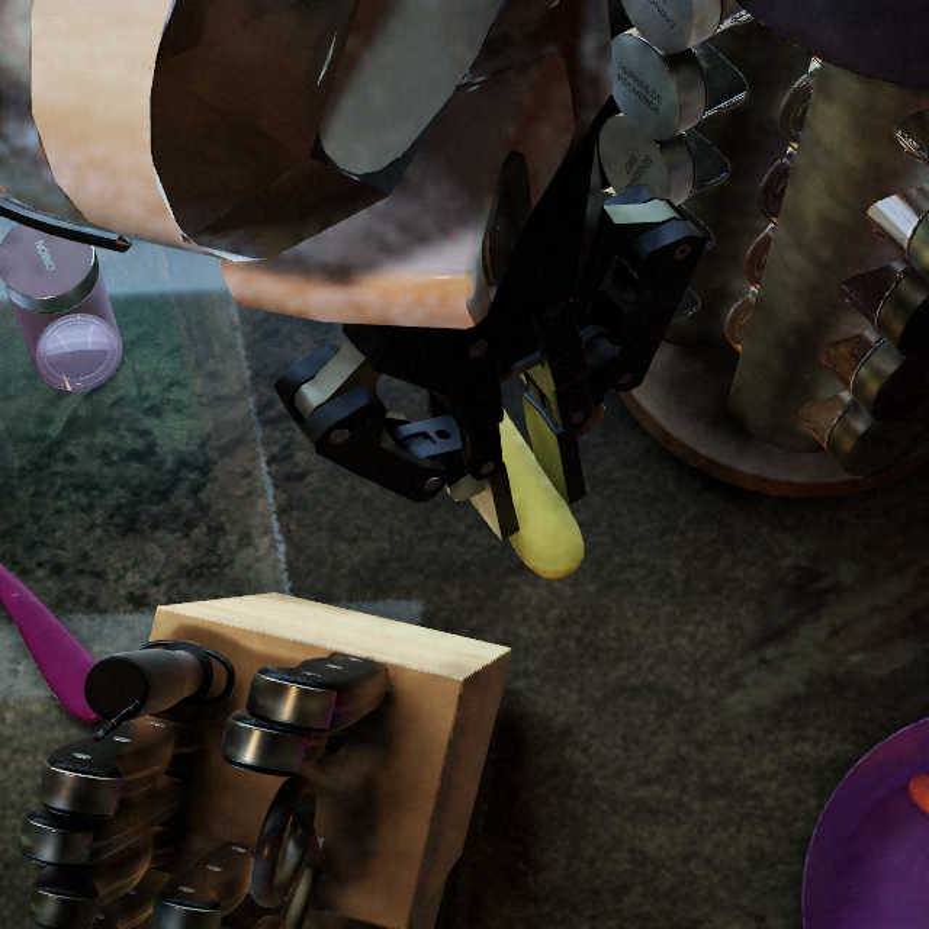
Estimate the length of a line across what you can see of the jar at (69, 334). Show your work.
True size ≈ 4.3 cm
Edge pixels: (27, 348), (115, 320)
Apparent size = √((115 − 27)² + (348 − 320)²) = 92 px
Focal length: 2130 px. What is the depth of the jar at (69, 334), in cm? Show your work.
Distance from the camera = focal length × true size / apparent size = 2130 × 4.3 / 92 = 99.6 cm
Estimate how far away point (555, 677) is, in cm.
95.9
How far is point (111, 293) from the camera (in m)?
1.04
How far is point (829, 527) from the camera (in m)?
0.99
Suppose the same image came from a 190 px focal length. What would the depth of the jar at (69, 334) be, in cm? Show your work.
Distance from the camera = focal length × true size / apparent size = 190 × 4.3 / 92 = 8.9 cm
